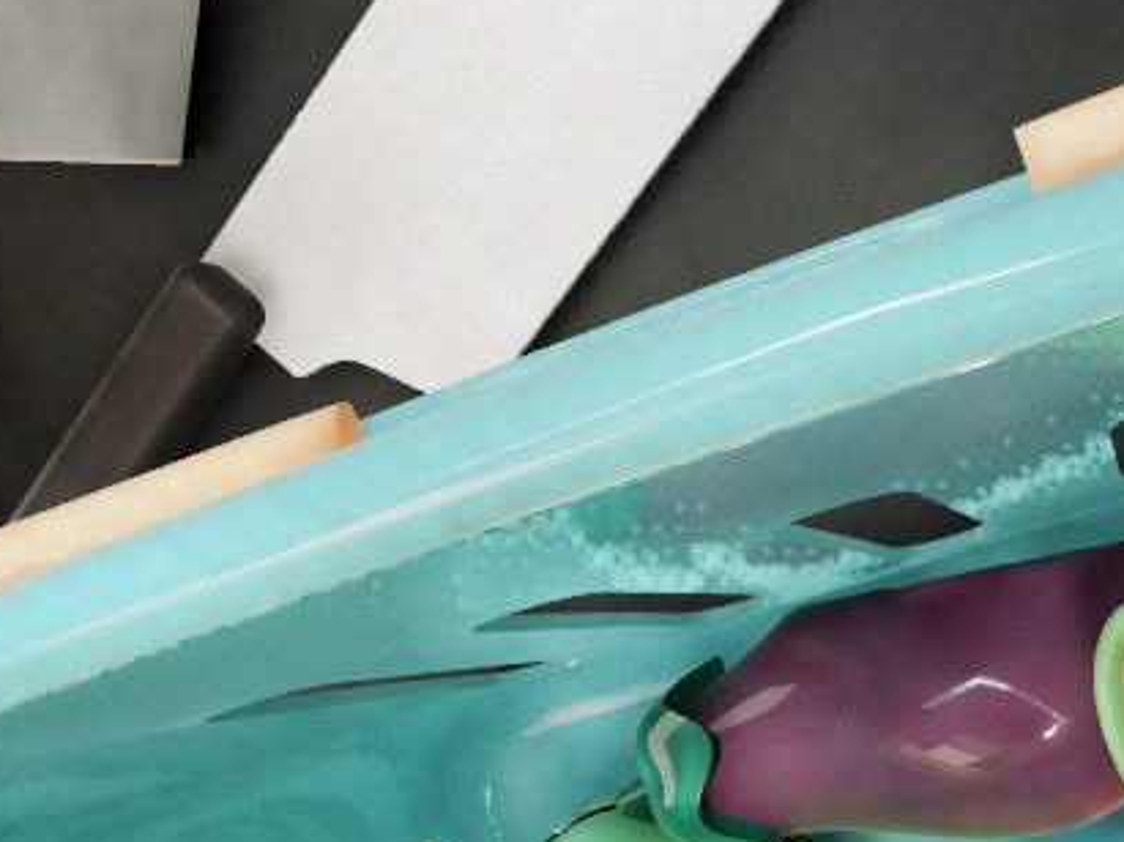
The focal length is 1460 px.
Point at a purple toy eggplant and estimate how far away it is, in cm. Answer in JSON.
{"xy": [819, 728], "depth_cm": 17.7}
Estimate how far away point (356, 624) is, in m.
0.111
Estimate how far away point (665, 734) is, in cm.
19.1
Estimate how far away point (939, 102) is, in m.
0.204
